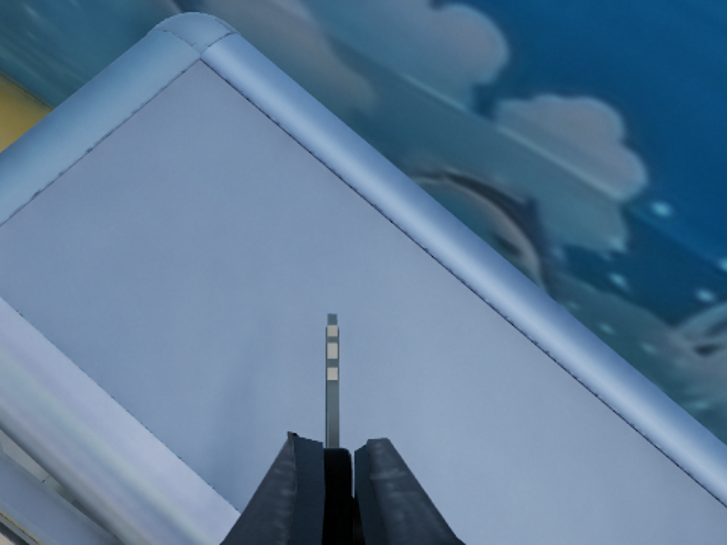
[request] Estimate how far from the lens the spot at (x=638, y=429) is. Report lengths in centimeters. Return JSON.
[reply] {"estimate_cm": 22.3}
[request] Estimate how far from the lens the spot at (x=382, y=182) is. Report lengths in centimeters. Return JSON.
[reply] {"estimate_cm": 23.1}
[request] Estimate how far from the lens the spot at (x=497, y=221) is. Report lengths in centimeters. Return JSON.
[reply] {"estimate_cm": 36.4}
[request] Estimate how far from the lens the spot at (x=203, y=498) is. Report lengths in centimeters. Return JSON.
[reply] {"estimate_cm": 19.9}
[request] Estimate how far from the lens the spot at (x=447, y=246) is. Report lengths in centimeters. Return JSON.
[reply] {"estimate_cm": 22.9}
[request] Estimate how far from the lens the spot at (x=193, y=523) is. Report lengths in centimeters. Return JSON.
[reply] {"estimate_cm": 19.8}
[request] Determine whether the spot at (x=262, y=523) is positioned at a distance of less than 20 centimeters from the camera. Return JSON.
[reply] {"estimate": true}
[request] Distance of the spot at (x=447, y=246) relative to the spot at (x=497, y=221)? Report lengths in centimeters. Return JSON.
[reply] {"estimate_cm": 13.8}
